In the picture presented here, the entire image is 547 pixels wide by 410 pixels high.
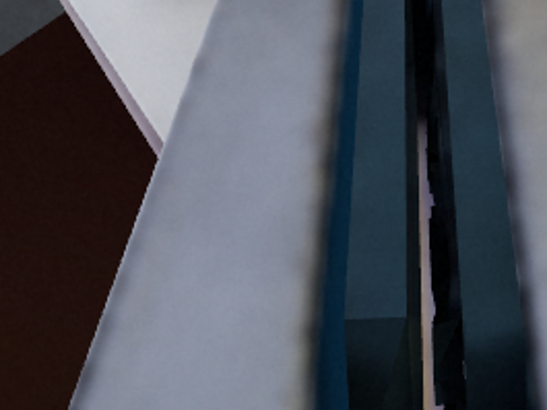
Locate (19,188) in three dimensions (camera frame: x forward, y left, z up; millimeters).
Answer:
(1090, 198, 13)

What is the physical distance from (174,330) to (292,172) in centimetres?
1.0

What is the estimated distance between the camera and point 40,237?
3.655 ft

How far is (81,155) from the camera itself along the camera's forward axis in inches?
41.75

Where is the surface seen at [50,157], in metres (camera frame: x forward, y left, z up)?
(1.067, 0.170, 0.037)

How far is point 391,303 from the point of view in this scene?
1.73 inches

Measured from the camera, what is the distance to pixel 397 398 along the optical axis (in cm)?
4.4

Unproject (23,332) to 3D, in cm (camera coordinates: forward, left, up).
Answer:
(117.6, 20.9, -10.7)

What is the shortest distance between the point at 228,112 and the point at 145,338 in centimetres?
1.5

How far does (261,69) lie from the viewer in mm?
60

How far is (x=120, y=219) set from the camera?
1088 millimetres

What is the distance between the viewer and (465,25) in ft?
0.209

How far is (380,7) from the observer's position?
0.211 feet

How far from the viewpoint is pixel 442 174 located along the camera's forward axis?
56 millimetres
